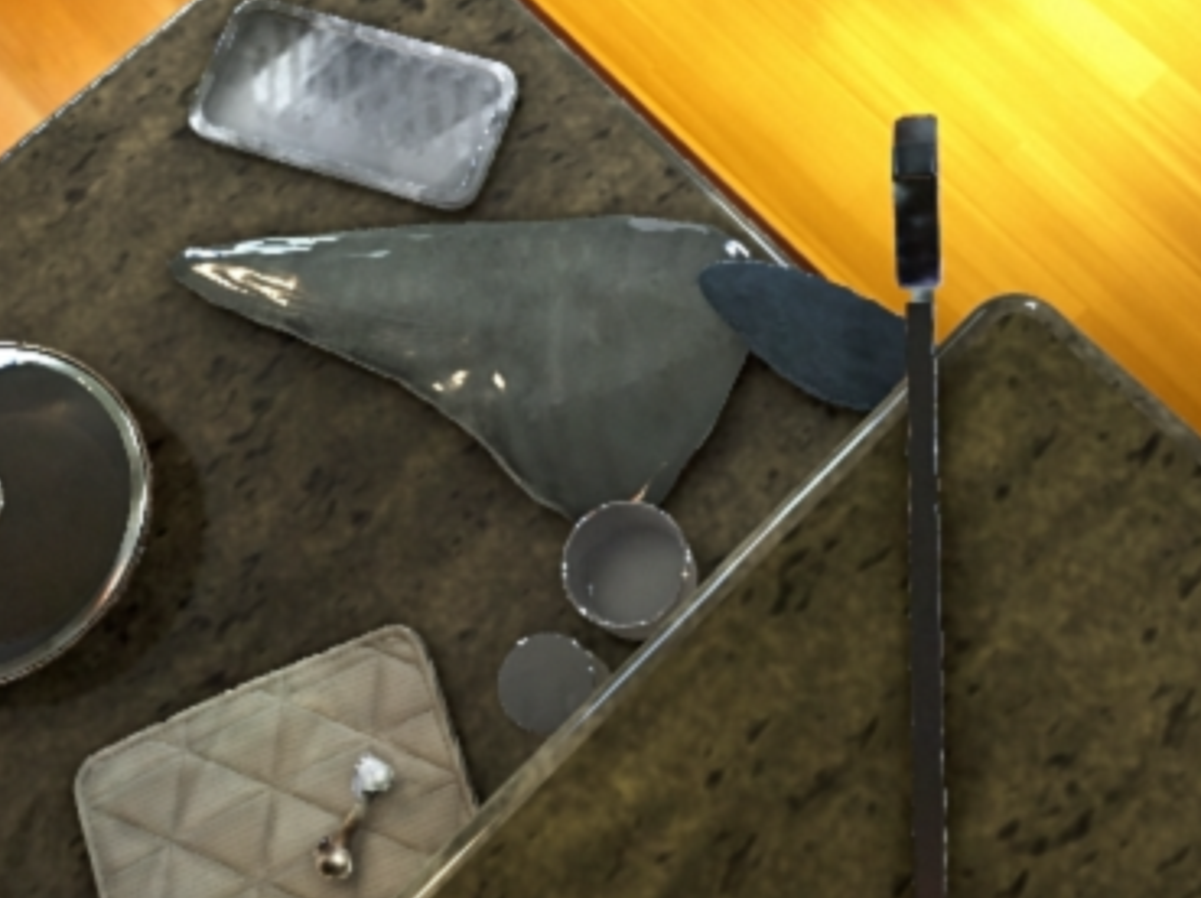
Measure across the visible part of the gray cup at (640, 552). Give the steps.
Real size ≈ 7.3 cm
Edge pixels: (582, 611), (673, 520)
Apparent size = sqrt((673 - 582)^2 + (611 - 520)^2) = 129 px
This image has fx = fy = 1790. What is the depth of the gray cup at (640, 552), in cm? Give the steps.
Depth = focal length * real size / apparent size = 1790 * 7.3 / 129 = 101.3 cm
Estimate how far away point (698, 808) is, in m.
0.829
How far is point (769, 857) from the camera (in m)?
0.820
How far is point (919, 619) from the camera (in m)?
0.836
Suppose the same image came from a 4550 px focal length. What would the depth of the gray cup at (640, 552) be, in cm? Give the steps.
Depth = focal length * real size / apparent size = 4550 * 7.3 / 129 = 257.5 cm
